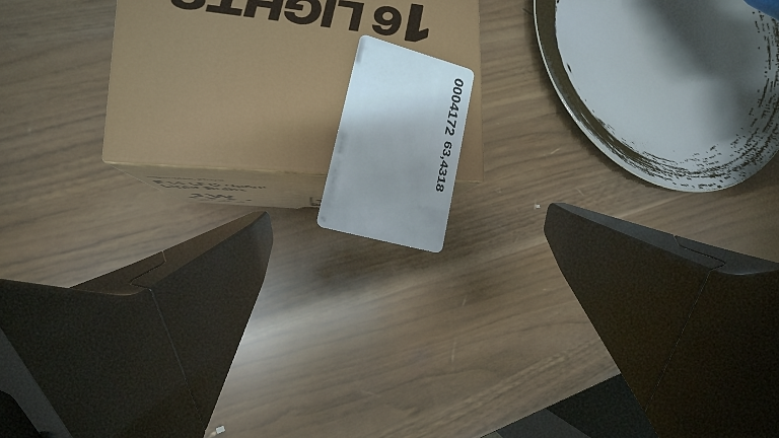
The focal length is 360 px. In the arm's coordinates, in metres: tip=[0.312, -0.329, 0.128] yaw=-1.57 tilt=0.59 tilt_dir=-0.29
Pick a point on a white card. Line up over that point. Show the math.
White card: at (424, 128)
Where the gripper would land: (385, 231)
Error right in the picture: about 0.019 m
Error up in the picture: about 0.045 m
Picture right, in the arm's axes = (cos(yaw), sin(yaw)) = (cos(-1.57), sin(-1.57)) = (0.001, -1.000)
Picture up, in the arm's axes = (-sin(yaw), cos(yaw)) = (1.000, 0.001)
Move = error right * picture right + error up * picture up = 0.019 * (0.001, -1.000) + 0.045 * (1.000, 0.001) = (0.045, -0.019) m
Target = tip + move = (0.312, -0.329) + (0.045, -0.019) = (0.357, -0.348) m
Length of the move = sqrt(0.045^2 + (-0.019)^2) = 0.049 m
Already lined up (within 0.02 m)? 0.049 >= 0.02, so no
